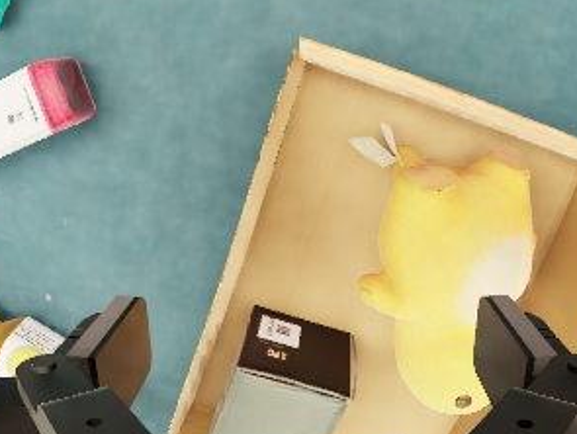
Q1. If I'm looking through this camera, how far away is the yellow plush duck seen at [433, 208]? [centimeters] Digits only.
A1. 34.4

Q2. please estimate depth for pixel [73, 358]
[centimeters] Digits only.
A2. 10.9

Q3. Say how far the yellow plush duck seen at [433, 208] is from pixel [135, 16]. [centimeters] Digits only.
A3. 27.2

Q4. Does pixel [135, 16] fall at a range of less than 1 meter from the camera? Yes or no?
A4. yes

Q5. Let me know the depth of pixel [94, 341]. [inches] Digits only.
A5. 4.6

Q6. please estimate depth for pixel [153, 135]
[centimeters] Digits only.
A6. 45.7

